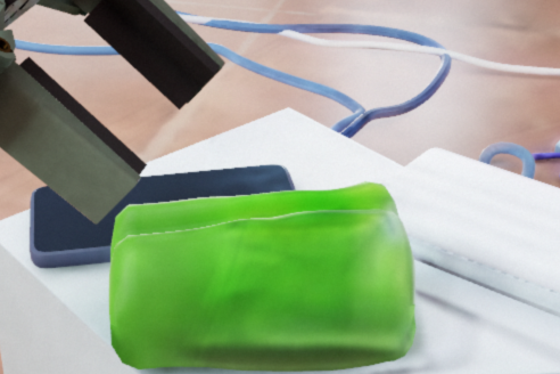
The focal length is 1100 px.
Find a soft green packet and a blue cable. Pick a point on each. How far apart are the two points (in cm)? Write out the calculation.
Soft green packet: at (326, 246), depth ≈ 49.1 cm
Blue cable: at (346, 125), depth ≈ 145.8 cm
Gap in the image plane ≈ 21.7 cm
Depth gap = 145.8 − 49.1 = 96.7 cm
Distance = √(gap in the image plane² + depth gap²) = √(21.7² + 96.7²) = 99.1 cm
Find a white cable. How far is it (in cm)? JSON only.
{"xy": [405, 48], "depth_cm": 167.5}
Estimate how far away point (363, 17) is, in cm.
184.5
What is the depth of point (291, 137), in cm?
68.6
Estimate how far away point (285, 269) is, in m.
0.49
